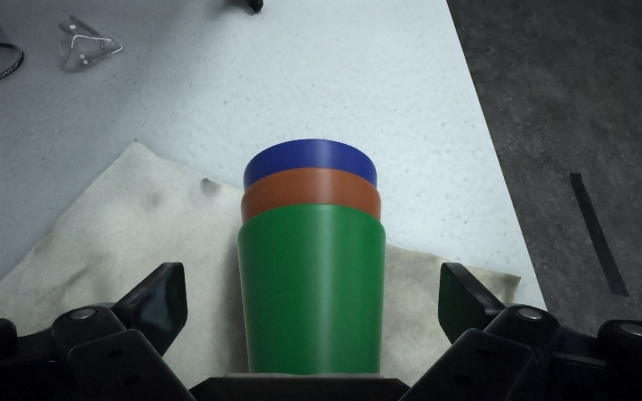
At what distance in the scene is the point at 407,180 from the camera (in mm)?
296

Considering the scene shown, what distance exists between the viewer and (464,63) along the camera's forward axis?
0.395m

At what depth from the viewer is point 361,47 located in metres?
0.413

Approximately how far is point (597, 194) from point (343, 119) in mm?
1458

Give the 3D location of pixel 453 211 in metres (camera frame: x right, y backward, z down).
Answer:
(0.093, -0.277, 0.008)

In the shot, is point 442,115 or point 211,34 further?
point 211,34

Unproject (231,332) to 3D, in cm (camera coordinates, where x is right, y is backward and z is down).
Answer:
(-5.0, -22.1, 7.3)

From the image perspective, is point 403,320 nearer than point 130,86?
Yes

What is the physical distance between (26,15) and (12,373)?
0.522 meters

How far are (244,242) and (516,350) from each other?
0.139 meters

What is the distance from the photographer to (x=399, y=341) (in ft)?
0.703

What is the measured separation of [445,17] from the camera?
0.455m

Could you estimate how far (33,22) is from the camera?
0.441 metres

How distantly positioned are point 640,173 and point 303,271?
1799 mm

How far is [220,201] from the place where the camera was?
273mm

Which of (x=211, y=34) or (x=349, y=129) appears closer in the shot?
(x=349, y=129)

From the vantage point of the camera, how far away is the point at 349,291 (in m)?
0.166
